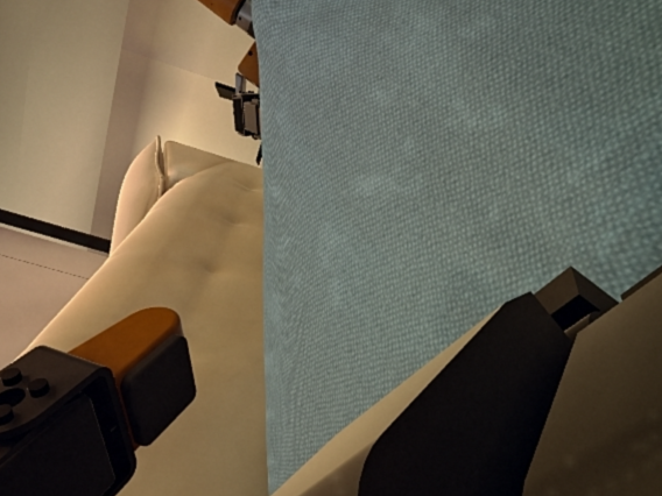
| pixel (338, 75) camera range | 280 mm |
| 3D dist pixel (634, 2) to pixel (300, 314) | 211 mm |
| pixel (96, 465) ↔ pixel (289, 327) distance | 196 mm |
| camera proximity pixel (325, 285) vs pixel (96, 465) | Pixel (96, 465) |
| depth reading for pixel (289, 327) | 319 mm |
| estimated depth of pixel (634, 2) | 153 mm |
